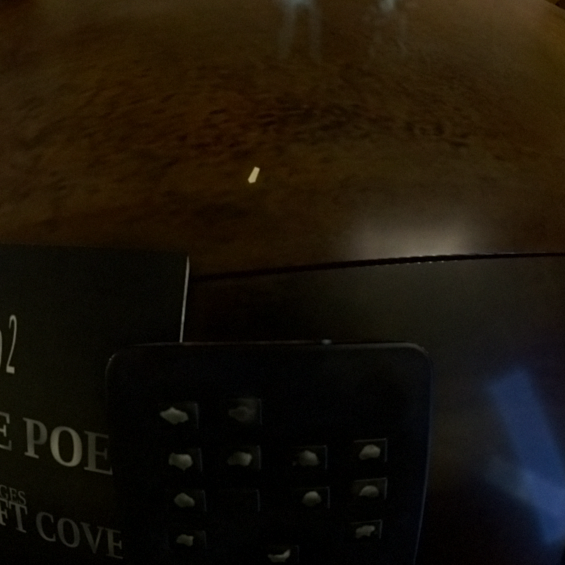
Query: Give me the depth of the remote control at pixel (236, 498). (Unit: inches) Answer in JSON.
Result: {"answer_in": 2.1}
Query: Give me the depth of the spot at (124, 132). (Unit: inches) Answer in JSON.
Result: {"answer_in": 6.2}
Query: Give me the depth of the spot at (415, 35). (Unit: inches) Answer in JSON.
Result: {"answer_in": 7.8}
